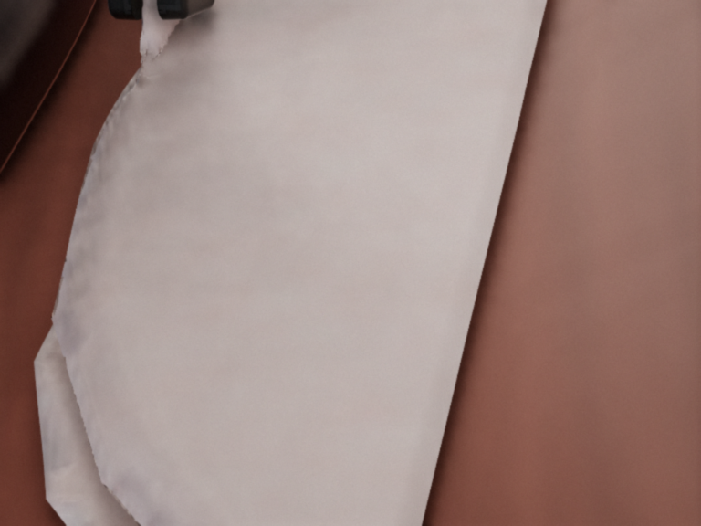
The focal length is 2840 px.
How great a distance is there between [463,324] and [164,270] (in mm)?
68

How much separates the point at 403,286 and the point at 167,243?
0.186ft

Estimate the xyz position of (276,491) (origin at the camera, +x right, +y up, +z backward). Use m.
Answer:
(-0.014, -0.043, -0.539)

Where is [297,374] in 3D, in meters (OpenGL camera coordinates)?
(-0.011, -0.022, -0.565)

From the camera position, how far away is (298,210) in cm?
60.7

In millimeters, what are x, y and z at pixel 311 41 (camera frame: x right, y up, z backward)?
(-9, 51, -658)

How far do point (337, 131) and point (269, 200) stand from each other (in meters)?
0.03

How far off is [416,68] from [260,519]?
146 millimetres

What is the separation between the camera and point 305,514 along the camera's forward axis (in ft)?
1.75

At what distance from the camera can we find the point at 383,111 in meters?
0.63

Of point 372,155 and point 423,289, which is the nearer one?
point 423,289

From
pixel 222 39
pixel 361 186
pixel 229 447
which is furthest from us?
pixel 222 39

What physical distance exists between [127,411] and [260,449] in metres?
0.03

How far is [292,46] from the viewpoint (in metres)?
0.66

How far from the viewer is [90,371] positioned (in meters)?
0.58

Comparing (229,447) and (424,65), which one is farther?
(424,65)

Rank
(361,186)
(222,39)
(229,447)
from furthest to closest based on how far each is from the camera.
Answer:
1. (222,39)
2. (361,186)
3. (229,447)

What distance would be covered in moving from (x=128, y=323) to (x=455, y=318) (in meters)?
0.07

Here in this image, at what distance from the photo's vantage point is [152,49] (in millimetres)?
666

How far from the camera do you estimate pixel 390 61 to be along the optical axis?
0.65 metres

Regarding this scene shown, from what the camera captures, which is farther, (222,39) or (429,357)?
(222,39)

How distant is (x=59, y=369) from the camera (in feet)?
1.98

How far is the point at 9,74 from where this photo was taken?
68.7cm
